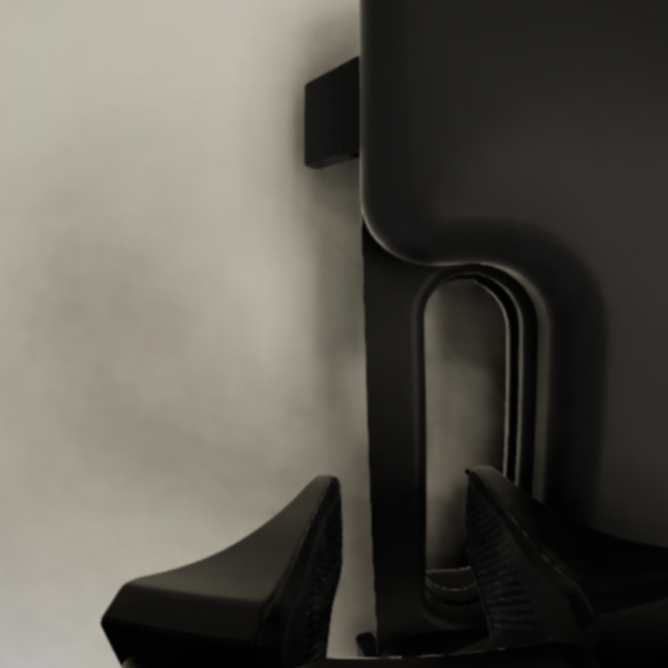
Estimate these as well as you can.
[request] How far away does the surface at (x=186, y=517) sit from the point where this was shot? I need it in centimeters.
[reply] About 16.3 centimeters from the camera.
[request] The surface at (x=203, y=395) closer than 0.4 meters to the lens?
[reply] yes
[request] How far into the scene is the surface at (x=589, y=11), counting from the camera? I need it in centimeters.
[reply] I'd say 7.3 centimeters.
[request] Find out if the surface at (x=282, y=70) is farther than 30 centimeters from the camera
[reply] no
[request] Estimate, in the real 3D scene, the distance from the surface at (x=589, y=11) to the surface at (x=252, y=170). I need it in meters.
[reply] Straight line: 0.107 meters.
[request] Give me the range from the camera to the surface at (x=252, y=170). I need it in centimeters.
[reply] About 14.5 centimeters from the camera.
